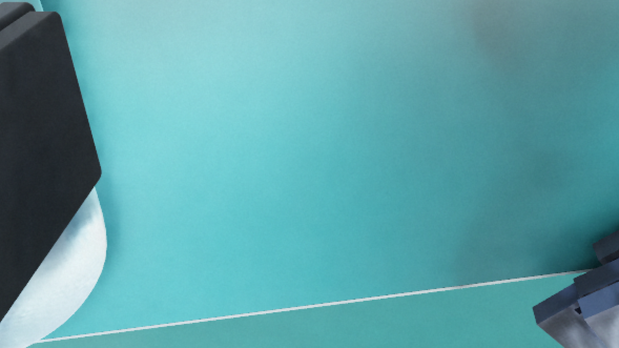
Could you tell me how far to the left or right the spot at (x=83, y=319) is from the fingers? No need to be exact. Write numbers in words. left eleven centimetres
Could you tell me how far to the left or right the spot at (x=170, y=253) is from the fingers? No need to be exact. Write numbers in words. left seven centimetres
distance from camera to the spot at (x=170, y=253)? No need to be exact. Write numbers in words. twenty-two centimetres
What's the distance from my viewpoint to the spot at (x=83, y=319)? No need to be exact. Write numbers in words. twenty-four centimetres
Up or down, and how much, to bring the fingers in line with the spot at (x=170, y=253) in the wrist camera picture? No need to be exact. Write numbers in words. down eleven centimetres
